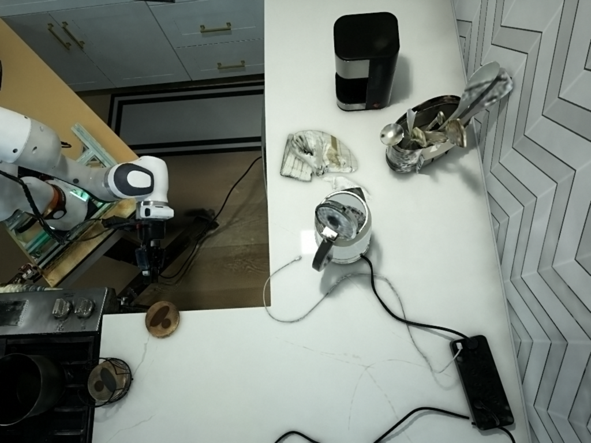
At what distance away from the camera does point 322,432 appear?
1029mm

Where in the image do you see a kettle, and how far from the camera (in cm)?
(350, 228), 87.1 cm

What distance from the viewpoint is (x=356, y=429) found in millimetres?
1023

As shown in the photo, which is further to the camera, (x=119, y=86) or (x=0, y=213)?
(x=119, y=86)

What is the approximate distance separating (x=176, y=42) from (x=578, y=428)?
83.88 inches

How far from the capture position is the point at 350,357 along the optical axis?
1071mm

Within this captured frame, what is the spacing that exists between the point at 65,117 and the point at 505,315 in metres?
1.727

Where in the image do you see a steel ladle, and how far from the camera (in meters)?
(391, 135), 1.029 meters

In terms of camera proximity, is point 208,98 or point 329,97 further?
point 208,98

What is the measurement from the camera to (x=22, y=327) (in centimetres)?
118.8

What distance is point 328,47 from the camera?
134.2 cm

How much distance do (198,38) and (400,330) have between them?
1.693 metres

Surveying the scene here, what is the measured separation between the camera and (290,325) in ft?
3.645

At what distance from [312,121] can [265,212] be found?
968mm

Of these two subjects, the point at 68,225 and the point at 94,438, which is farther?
the point at 68,225

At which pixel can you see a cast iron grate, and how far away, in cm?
(90,340), 113.7 cm

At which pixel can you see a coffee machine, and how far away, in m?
(361, 72), 1.079 m

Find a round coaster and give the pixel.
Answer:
(158, 315)

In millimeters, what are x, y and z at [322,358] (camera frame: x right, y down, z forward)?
(74, 369, 1078)

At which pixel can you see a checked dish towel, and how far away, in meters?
[309, 146], 1.205 meters

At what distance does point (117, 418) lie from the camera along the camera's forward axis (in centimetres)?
109.4

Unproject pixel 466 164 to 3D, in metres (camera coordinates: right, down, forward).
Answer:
(0.503, -0.169, 1.180)

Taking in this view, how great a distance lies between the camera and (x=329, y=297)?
1.119m
